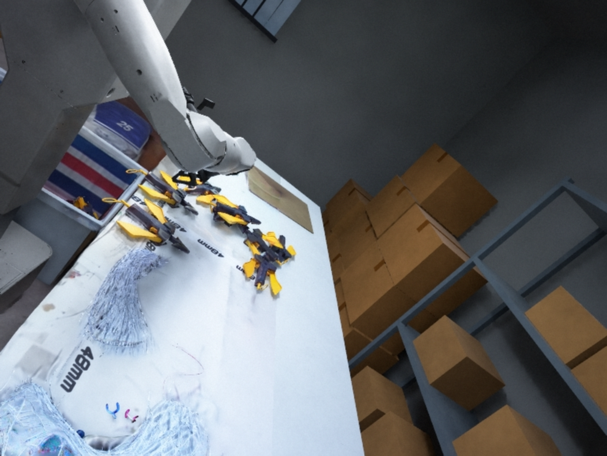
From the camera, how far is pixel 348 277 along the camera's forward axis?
9.771 ft

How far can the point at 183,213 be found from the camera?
4.770ft

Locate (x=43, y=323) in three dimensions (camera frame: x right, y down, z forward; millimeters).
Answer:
(-496, 182, 795)

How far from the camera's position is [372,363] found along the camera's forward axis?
2.730m

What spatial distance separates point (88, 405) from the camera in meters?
0.741

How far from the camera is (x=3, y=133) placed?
1092 mm

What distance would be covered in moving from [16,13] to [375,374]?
2271mm

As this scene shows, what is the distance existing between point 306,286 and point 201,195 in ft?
1.815

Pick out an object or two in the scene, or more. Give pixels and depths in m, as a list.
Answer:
- cardboard sheet [288, 199]: 2.352 m
- toy [233, 212]: 1.589 m

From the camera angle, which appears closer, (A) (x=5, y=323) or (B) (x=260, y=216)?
(A) (x=5, y=323)

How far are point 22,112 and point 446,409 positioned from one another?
197.5 centimetres

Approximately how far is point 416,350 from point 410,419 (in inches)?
17.55

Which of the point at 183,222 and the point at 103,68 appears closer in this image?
the point at 103,68

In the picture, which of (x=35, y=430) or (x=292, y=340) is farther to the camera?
(x=292, y=340)

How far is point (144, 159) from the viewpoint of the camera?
10.268 ft

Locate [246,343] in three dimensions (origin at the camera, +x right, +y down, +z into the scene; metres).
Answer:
(-0.161, 0.324, 1.173)

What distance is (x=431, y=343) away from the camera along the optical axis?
7.033 ft

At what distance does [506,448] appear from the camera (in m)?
1.537
